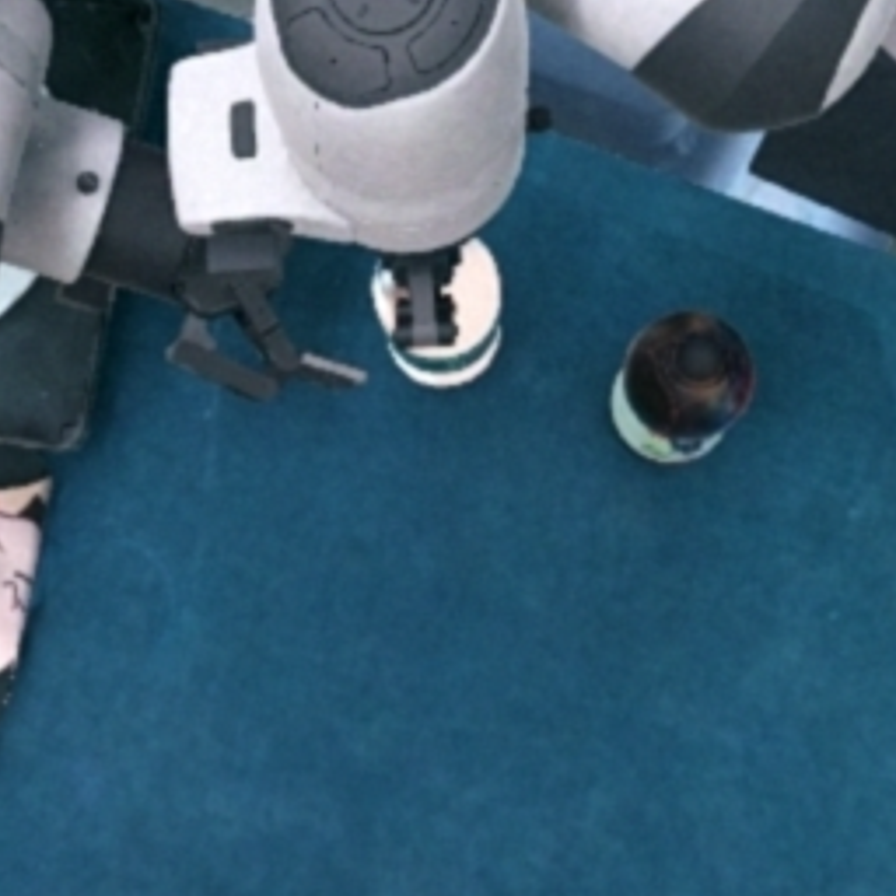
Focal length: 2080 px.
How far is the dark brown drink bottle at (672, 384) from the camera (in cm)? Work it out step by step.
True size: about 6.4 cm
Endpoints: (623, 360), (737, 417)
Size in the image = sqrt((737 - 623)^2 + (417 - 360)^2) = 127 px
Distance = focal length * true size / size in the image = 2080 * 6.4 / 127 = 104.8 cm
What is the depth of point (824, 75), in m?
0.650
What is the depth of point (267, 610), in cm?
119.8
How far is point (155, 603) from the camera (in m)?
1.203
